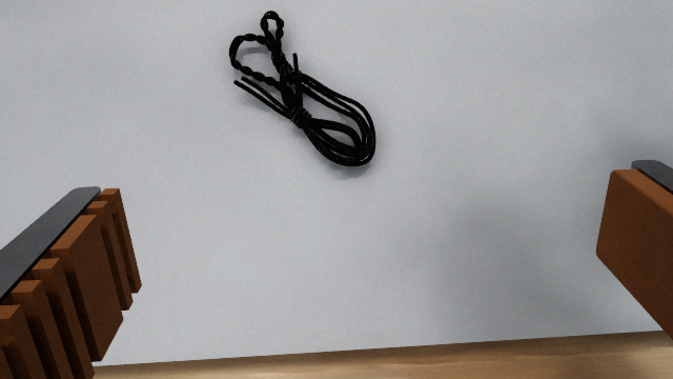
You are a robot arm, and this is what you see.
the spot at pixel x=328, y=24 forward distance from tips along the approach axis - 15 cm.
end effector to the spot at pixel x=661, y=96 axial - 12 cm.
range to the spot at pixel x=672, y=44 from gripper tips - 19 cm.
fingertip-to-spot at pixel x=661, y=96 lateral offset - Right by 12 cm.
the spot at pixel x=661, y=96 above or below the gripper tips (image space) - Above.
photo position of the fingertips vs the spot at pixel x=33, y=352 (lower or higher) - Higher.
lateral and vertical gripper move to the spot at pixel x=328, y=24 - Left by 0 cm; up by 1 cm.
